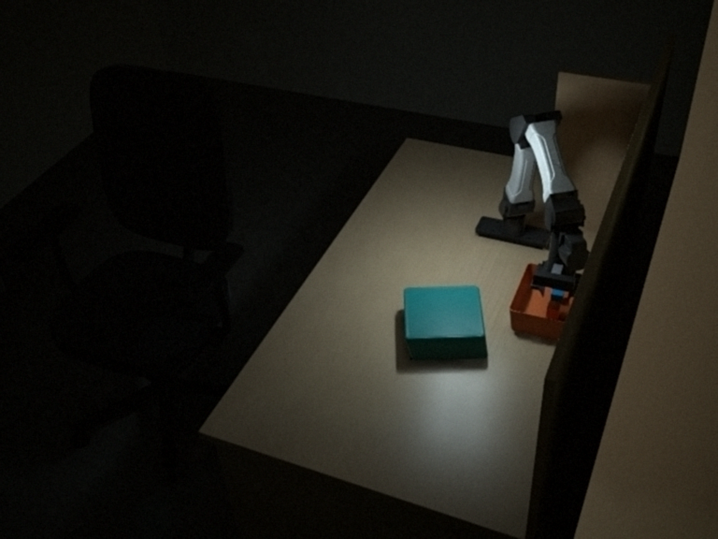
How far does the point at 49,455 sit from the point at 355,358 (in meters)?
1.325

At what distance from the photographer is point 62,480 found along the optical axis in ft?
9.002

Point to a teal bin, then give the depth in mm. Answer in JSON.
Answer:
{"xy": [455, 323], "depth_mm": 2030}

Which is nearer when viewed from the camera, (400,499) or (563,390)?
(563,390)

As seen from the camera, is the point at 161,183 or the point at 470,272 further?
the point at 161,183

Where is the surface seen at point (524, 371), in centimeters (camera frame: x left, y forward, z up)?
(-38.3, 199.6, -23.4)

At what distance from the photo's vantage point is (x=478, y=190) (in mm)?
2546

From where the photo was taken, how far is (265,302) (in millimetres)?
3328

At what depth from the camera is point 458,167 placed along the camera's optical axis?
2640 mm

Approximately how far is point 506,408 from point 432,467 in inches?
9.05

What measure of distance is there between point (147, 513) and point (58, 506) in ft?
0.937

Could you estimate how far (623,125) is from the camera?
7.013 feet

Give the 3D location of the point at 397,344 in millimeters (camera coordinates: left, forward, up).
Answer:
(-93, 2083, -181)

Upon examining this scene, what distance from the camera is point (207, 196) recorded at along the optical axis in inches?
100.88

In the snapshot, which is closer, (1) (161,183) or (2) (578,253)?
(2) (578,253)

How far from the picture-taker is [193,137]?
2.474 metres

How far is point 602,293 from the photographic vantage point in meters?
1.862

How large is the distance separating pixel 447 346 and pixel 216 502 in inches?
41.39
